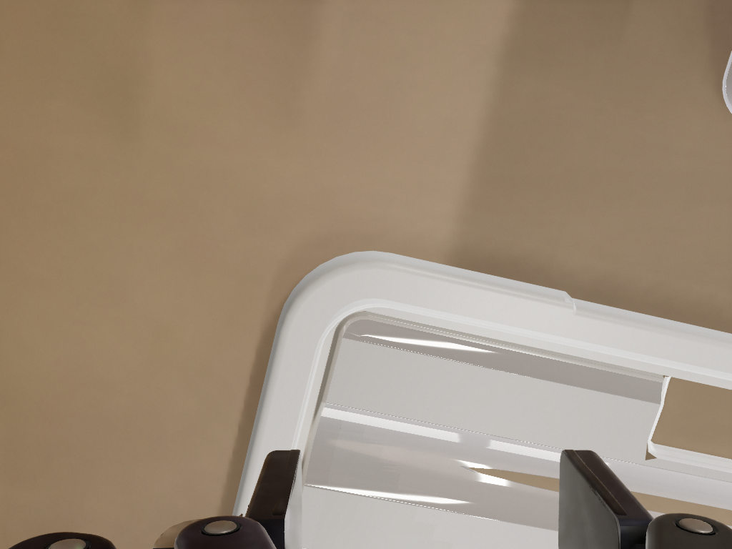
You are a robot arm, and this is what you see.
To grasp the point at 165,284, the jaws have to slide left.
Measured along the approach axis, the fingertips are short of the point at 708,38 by one hundred forty-six millimetres.
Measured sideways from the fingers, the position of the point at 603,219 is seventy-six millimetres to the right.
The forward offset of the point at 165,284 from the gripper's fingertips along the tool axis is one hundred forty-three millimetres.
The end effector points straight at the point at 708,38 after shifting one hundred nine millimetres to the right and one hundred thirteen millimetres up.
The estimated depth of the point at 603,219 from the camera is three hundred two millimetres.
